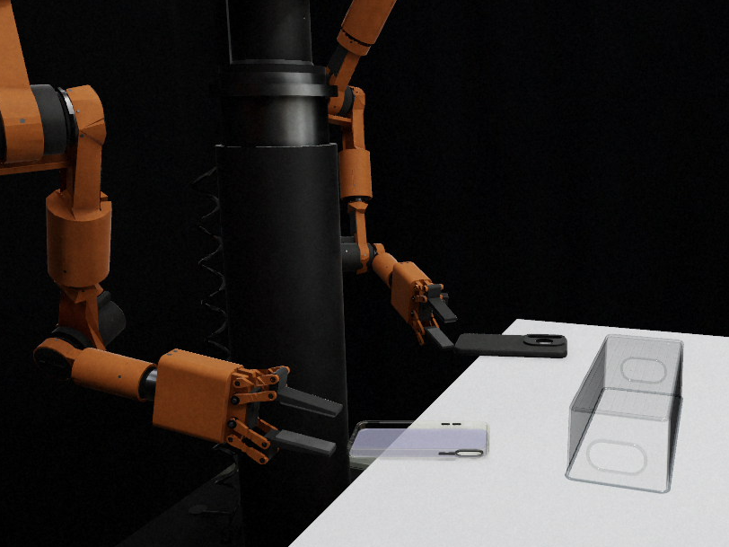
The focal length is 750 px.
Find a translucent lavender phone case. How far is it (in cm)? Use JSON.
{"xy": [448, 445], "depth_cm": 79.5}
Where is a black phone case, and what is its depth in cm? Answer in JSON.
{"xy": [502, 340], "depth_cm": 113.0}
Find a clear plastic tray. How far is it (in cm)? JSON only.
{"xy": [623, 367], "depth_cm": 82.1}
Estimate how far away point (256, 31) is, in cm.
91.6
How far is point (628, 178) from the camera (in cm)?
201.8
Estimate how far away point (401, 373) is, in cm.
226.5
